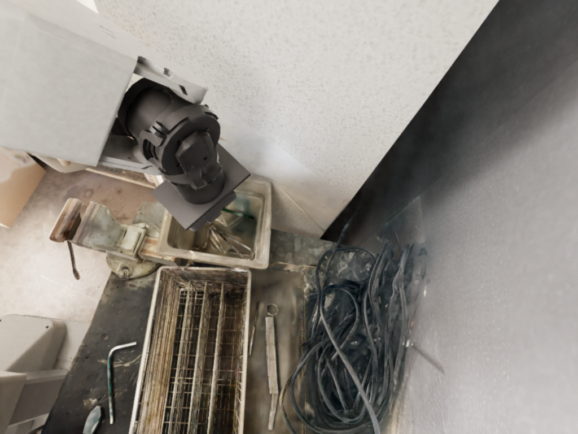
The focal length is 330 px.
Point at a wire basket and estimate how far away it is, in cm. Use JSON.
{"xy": [165, 363], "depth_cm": 58.7}
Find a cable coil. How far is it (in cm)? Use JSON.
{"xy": [322, 336], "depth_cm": 66.3}
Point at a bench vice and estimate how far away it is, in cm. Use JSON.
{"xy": [120, 249], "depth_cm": 63.7}
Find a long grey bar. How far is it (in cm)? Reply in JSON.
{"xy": [269, 353], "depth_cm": 65.3}
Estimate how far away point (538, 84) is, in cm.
52.0
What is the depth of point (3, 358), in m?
1.188
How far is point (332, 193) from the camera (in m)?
0.605
